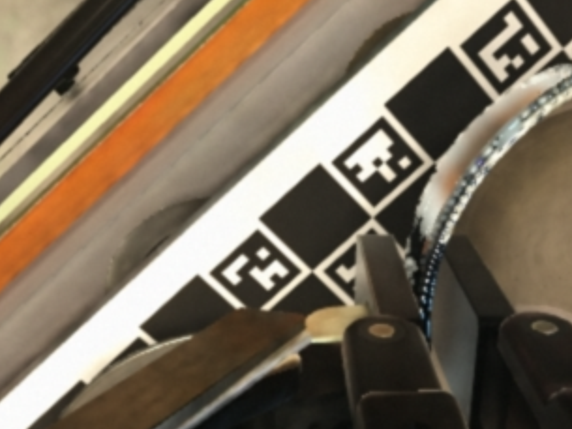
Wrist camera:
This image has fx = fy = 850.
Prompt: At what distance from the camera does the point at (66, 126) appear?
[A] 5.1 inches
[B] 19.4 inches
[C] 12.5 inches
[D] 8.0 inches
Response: B

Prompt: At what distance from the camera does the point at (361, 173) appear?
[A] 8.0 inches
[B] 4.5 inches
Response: A

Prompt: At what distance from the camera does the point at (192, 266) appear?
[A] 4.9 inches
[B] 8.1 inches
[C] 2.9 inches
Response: B

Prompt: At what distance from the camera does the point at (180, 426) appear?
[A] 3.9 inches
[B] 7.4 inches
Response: A

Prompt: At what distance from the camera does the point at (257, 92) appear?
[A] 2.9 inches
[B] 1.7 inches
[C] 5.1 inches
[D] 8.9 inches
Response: D

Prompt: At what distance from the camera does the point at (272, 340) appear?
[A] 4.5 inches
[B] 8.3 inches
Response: A

